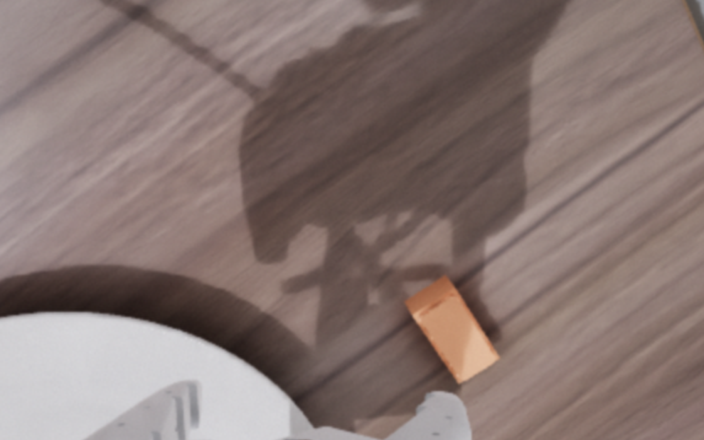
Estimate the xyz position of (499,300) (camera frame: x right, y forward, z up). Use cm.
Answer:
(4.8, 27.4, -2.7)

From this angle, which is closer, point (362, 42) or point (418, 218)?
point (362, 42)

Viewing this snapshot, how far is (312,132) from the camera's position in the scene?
241mm

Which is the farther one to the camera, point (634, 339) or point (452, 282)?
point (634, 339)

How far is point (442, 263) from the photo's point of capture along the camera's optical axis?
265 mm

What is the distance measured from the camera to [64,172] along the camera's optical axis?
0.230m

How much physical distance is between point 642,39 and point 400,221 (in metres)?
0.089

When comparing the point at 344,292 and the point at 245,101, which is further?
the point at 344,292

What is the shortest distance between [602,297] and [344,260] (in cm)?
9.1

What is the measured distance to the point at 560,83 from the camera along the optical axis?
0.251 meters

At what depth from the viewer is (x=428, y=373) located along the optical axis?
0.914ft

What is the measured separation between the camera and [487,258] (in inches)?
10.53

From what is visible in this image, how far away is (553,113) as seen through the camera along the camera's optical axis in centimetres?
25.4

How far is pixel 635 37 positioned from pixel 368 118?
83 millimetres

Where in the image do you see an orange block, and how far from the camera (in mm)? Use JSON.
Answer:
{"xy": [462, 327], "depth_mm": 261}

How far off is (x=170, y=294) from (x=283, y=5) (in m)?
0.092

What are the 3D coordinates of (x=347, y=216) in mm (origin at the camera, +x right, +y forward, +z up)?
(-1, 252, 1)

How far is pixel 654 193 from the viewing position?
27.1 cm
